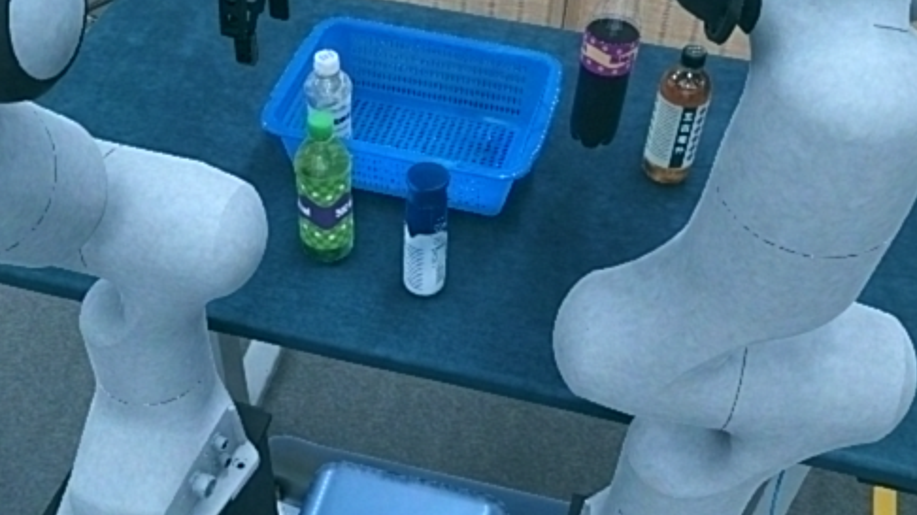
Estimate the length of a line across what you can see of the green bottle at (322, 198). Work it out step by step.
Real size ≈ 6.1 cm
Edge pixels: (298, 199), (350, 197)
Size in the image = sqrt((350 - 298)^2 + (199 - 197)^2) = 52 px
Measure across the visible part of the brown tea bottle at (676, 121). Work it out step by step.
Real size ≈ 6.2 cm
Edge pixels: (653, 116), (701, 127)
Size in the image = sqrt((701 - 653)^2 + (127 - 116)^2) = 49 px
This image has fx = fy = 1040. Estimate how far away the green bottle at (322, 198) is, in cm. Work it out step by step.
Depth = focal length * real size / size in the image = 1040 * 6.1 / 52 = 122.0 cm
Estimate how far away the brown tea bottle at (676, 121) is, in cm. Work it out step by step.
Depth = focal length * real size / size in the image = 1040 * 6.2 / 49 = 131.6 cm
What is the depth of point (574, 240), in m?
1.318
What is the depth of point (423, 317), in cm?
122.5
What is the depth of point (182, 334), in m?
0.908
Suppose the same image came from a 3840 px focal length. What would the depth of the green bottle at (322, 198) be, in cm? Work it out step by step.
Depth = focal length * real size / size in the image = 3840 * 6.1 / 52 = 450.5 cm
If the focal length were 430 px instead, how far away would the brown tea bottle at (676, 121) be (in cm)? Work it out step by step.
Depth = focal length * real size / size in the image = 430 * 6.2 / 49 = 54.4 cm
